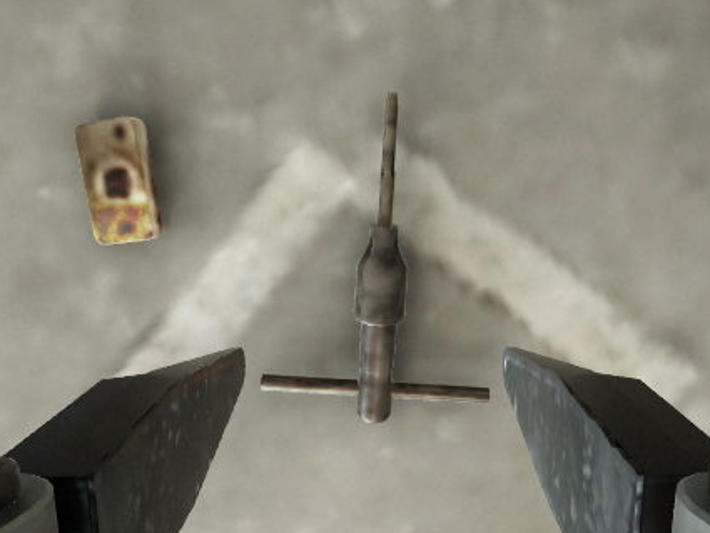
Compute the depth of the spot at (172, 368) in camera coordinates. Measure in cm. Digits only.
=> 8.9
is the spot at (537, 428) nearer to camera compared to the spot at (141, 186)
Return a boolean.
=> true
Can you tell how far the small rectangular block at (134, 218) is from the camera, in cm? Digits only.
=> 18.5
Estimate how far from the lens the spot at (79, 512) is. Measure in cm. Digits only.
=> 5.7
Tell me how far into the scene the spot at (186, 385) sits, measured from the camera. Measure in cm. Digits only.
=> 8.2
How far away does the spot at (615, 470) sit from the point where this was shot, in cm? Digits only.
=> 5.9
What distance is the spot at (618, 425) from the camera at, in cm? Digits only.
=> 6.4
